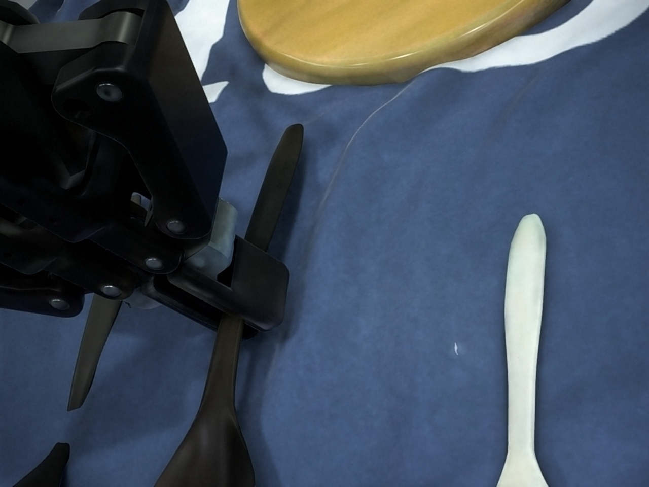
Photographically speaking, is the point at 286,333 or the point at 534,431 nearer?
the point at 534,431

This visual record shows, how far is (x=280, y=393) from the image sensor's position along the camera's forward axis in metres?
0.29

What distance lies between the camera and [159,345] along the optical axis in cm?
33.7

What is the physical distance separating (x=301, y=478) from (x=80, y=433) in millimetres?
85

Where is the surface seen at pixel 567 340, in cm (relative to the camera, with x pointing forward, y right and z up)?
(27.1, 6.4, -2.6)

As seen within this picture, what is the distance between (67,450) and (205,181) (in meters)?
0.12

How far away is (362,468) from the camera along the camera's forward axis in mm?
276

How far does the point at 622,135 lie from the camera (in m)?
0.31

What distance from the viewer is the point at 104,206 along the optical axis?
254mm

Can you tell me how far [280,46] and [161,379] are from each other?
13.7 cm

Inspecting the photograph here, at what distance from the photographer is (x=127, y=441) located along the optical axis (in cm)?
31.8

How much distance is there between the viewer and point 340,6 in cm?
38.7

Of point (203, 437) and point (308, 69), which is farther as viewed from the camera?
point (308, 69)

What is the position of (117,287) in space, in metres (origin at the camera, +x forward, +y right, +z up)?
(0.279, -0.056, -0.012)

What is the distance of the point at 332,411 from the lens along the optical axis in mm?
290

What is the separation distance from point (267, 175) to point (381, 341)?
7.1 cm

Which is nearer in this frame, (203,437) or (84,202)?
(84,202)
